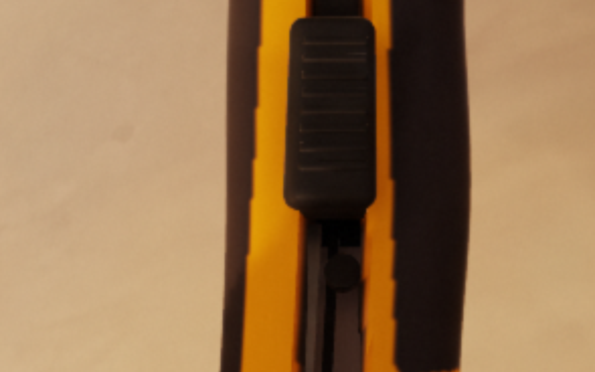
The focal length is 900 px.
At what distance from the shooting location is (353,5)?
130mm

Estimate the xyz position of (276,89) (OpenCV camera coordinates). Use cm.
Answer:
(-0.3, -1.3, 12.4)

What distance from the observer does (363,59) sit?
121 mm

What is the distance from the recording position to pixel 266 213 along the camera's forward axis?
118 millimetres

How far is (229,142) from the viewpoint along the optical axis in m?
0.125

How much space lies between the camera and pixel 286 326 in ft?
0.364

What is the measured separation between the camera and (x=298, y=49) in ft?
0.404

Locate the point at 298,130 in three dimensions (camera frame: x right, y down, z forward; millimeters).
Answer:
(0, -7, 118)

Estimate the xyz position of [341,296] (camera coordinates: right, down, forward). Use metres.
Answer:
(0.006, 0.014, 0.118)

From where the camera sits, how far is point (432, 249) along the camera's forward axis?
114 millimetres

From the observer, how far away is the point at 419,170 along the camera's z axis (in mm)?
118

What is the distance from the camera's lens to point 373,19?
0.127 meters

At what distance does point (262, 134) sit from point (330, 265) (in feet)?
0.066
